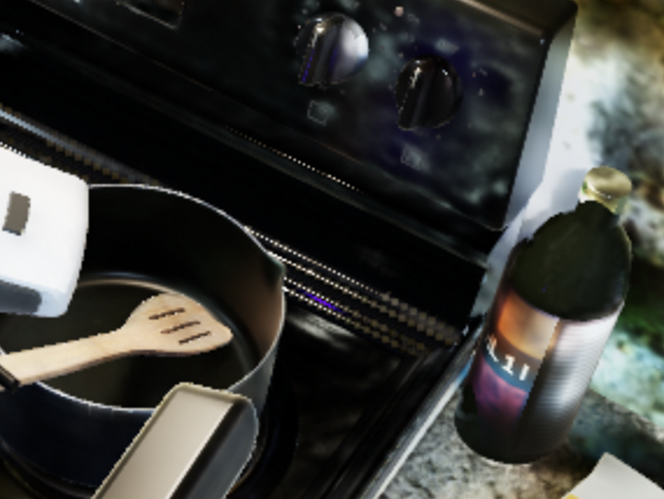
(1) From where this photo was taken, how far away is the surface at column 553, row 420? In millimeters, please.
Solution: 1223
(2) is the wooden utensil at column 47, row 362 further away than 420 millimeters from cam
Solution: Yes
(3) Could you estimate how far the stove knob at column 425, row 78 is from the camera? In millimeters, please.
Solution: 1086
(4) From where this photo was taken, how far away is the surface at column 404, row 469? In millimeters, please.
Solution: 1242
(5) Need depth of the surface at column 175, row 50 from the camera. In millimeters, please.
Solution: 1197
